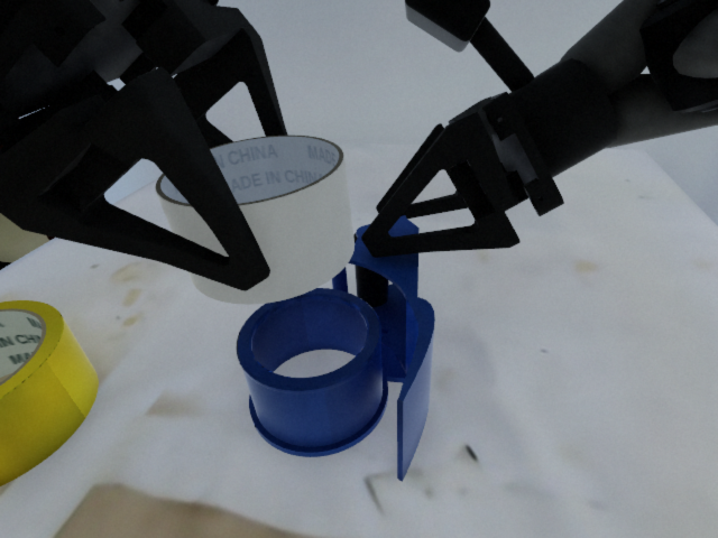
- what is distance of the blue tape dispenser at pixel (370, 327) to the camera
A: 21 centimeters
B: 30 centimeters
- A
- Give me the range from the camera to the point at (54, 433).
A: 21 centimeters
B: 33 centimeters
C: 13 centimeters
D: 8 centimeters
- A
- Is it the point at (284, 137) or the point at (147, 77) that's closer to the camera?
A: the point at (284, 137)
B: the point at (147, 77)
- B
- distance from camera to the point at (297, 154)?
A: 15 centimeters
B: 8 centimeters
C: 11 centimeters
D: 21 centimeters
- D
- Give the 3D distance separating the blue tape dispenser at pixel (370, 327) and the point at (147, 77).
A: 26 centimeters
B: 14 centimeters
C: 48 centimeters
- B
- From the camera's viewpoint, is the point at (617, 83) closer in than the point at (192, 163)?
A: Yes
B: No
- B
- Under 50 centimeters from the camera, the point at (258, 189)?
A: Yes
B: No
- A
